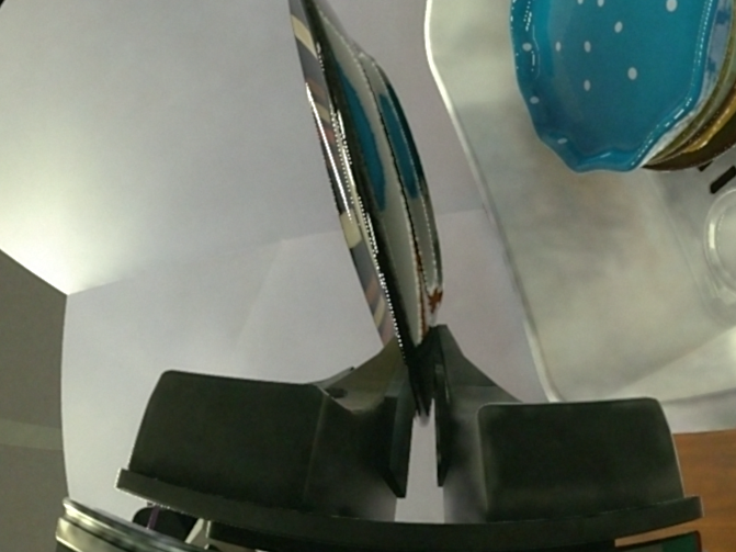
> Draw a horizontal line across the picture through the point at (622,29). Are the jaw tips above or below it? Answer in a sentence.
In the picture, the jaw tips are below the point at (622,29).
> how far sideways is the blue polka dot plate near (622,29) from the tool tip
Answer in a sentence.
The lateral move that lines the hand up with the blue polka dot plate near (622,29) is 9.7 cm right.
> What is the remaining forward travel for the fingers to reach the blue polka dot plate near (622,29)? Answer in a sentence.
In the gripper's forward direction, the gap from the tips to the blue polka dot plate near (622,29) measures 12.0 cm.
